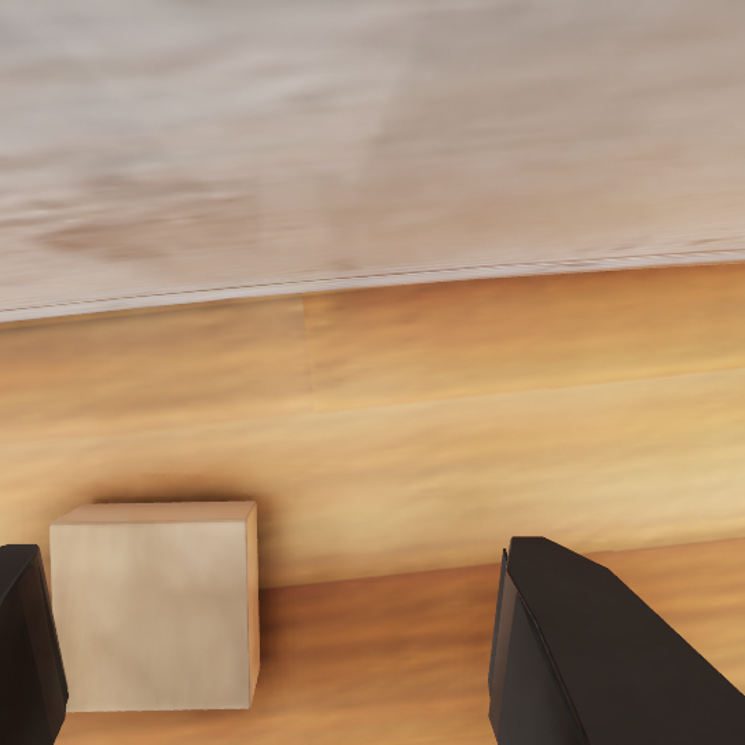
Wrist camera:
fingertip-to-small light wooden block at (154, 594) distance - 2.6 cm
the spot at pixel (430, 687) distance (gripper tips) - 4.7 cm
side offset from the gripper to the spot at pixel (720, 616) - Right: 7.4 cm
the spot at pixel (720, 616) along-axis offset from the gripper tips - 2.5 cm
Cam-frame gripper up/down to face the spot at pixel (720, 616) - Down
